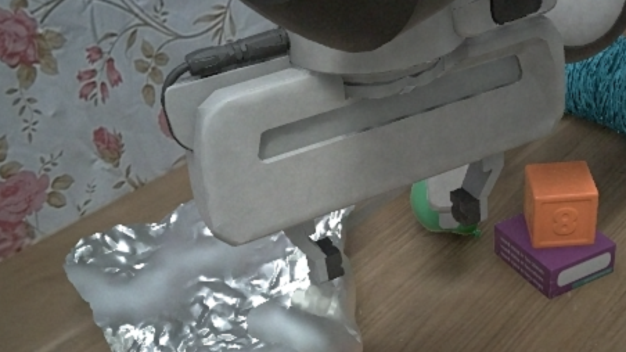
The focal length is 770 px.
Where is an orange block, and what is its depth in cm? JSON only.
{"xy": [562, 201], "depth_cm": 64.2}
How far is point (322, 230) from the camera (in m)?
0.709
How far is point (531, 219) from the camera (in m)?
0.673
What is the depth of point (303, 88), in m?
0.343
